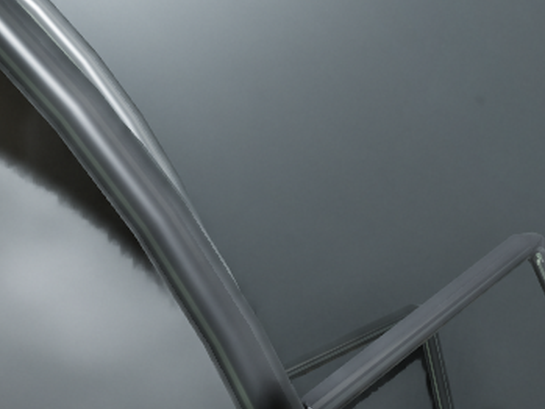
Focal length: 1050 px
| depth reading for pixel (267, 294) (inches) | 8 |
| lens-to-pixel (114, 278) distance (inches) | 5 |
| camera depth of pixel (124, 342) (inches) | 5 |
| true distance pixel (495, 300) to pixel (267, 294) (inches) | 2 |
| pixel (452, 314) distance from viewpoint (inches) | 4 |
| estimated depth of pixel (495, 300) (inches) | 8 |
